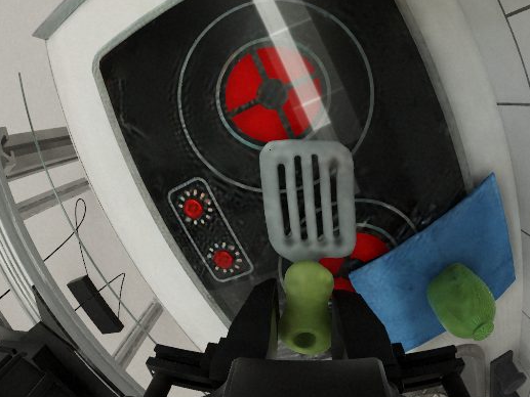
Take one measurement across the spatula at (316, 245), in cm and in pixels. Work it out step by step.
Real size ~ 3.1 cm
Opposite edges: (273, 248), (355, 244)
Size in the image = sqrt((355 - 273)**2 + (248 - 244)**2) = 82 px
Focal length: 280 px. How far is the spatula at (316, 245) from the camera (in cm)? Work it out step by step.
Distance from the camera = focal length * real size / size in the image = 280 * 3.1 / 82 = 10.6 cm
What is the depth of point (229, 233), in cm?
15.7
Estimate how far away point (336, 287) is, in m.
0.164
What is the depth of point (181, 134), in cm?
14.6
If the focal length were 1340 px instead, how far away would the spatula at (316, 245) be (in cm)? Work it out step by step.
Distance from the camera = focal length * real size / size in the image = 1340 * 3.1 / 82 = 50.7 cm
